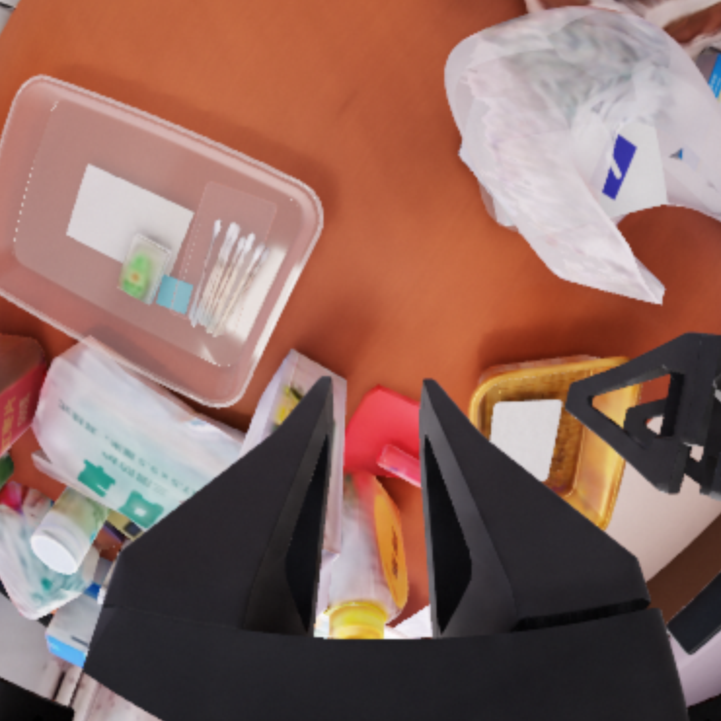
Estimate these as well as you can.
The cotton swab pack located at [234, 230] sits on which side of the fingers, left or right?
Left.
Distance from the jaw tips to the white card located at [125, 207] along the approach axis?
0.191 m.
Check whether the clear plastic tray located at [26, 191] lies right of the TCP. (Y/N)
N.
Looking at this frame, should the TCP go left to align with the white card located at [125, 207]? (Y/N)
Y.
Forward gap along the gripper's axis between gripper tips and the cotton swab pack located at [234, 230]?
0.181 m.
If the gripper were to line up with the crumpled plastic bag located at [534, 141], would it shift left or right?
Right.
